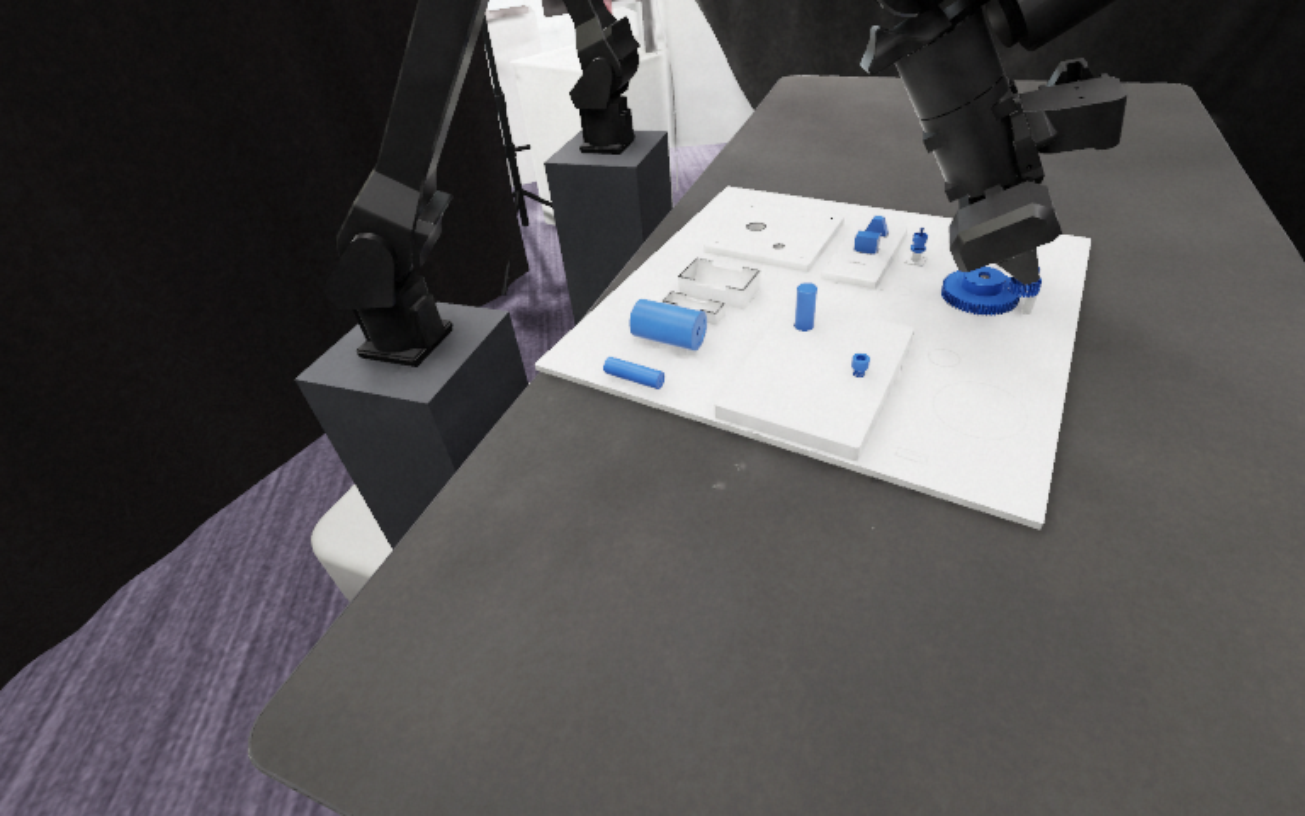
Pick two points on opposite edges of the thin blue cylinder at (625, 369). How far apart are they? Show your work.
Real span ≈ 5.2 cm
Edges: (603, 363), (664, 381)
Span in pixels = √((664 - 603)² + (381 - 363)²) = 64 px
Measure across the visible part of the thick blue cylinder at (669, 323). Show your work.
Real span ≈ 6.5 cm
Edges: (630, 314), (706, 333)
Span in pixels = √((706 - 630)² + (333 - 314)²) = 78 px
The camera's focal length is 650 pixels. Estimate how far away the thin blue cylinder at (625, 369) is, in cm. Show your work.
Depth = focal length · real span / span in pixels = 650 · 5.2 / 64 = 52.8 cm
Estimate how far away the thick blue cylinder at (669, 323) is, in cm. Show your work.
Depth = focal length · real span / span in pixels = 650 · 6.5 / 78 = 54.2 cm
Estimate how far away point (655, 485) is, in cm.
44.1
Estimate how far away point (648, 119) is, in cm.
216.0
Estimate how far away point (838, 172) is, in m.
0.804
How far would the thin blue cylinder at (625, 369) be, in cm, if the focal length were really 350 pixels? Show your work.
Depth = focal length · real span / span in pixels = 350 · 5.2 / 64 = 28.4 cm
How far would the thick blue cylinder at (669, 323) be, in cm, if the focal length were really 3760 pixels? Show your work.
Depth = focal length · real span / span in pixels = 3760 · 6.5 / 78 = 313.3 cm
